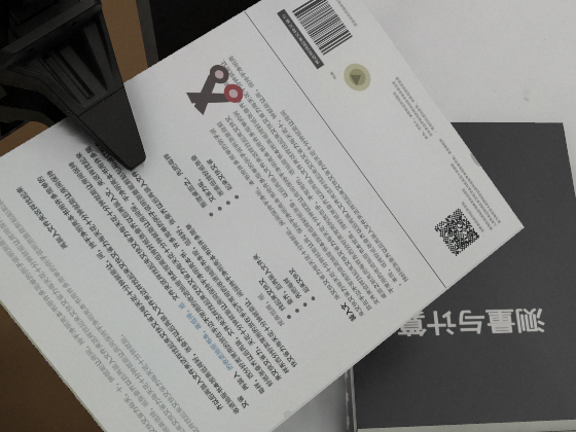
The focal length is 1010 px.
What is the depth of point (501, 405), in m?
0.712
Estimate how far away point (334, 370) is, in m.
0.537
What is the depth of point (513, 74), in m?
0.877
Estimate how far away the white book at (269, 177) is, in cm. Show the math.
Real size ~ 25.5 cm
Edge pixels: (45, 359), (409, 65)
Size in the image = sqrt((409 - 45)**2 + (359 - 65)**2) = 468 px
Distance = focal length * real size / size in the image = 1010 * 25.5 / 468 = 55.0 cm
